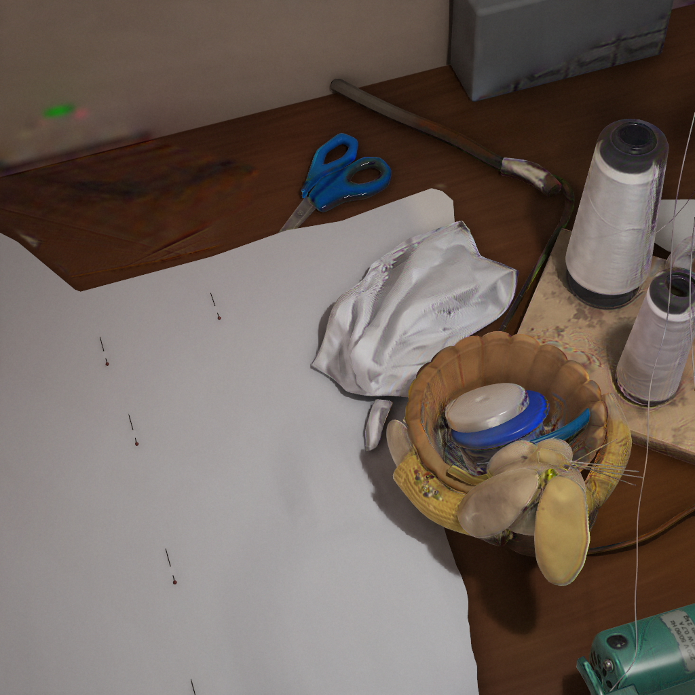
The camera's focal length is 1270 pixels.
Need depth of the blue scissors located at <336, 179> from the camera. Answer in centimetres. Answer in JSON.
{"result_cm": 115.6}
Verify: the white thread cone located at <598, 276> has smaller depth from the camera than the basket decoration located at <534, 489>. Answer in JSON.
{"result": false}
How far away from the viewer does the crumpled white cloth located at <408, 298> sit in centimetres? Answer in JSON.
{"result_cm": 103.3}
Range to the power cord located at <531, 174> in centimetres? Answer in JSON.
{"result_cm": 114.9}
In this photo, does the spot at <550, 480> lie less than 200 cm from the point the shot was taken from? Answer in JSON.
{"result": true}
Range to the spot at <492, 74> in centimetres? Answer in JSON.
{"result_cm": 120.0}
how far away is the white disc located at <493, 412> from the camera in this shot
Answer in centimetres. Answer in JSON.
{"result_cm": 93.1}
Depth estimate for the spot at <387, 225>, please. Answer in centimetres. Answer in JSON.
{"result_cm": 113.0}
